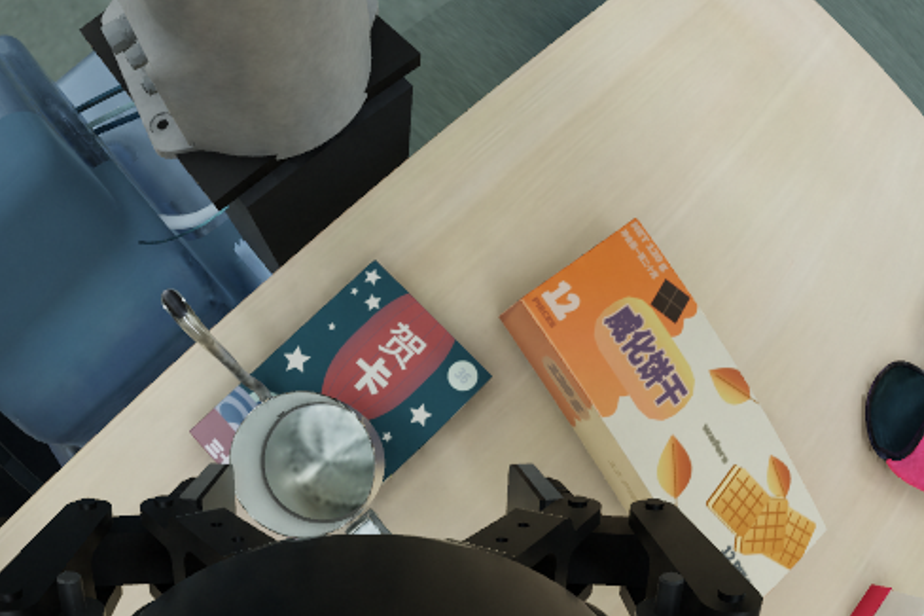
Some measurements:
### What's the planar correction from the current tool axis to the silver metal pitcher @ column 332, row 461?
left by 2.1 centimetres / down by 3.0 centimetres

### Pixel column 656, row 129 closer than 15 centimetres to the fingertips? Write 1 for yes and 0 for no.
0

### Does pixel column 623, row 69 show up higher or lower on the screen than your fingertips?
higher

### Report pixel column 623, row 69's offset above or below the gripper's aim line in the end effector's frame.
up by 22.4 centimetres

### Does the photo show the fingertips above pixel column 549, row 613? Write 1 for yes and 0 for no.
1

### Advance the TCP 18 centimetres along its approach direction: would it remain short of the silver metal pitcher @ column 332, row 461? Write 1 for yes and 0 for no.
0

